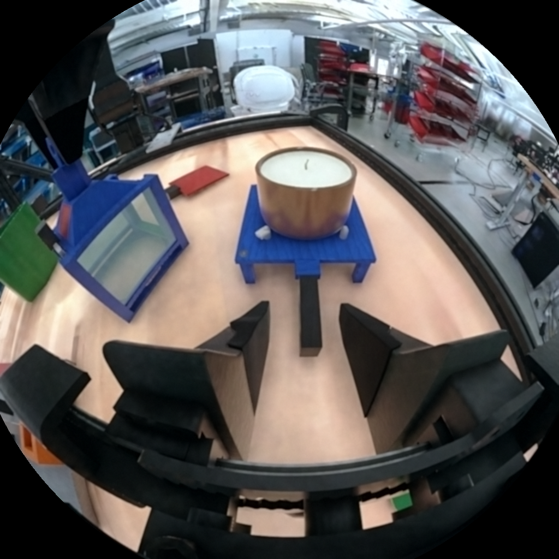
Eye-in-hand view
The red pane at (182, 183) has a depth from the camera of 226 millimetres.
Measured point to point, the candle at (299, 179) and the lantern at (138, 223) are 106 millimetres apart.
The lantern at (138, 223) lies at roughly 117 millimetres from the camera.
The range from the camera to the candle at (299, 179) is 107 millimetres.
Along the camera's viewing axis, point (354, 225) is 134 millimetres out.
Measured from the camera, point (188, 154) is 302 millimetres away.
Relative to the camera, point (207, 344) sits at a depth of 60 millimetres.
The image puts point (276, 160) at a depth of 123 millimetres.
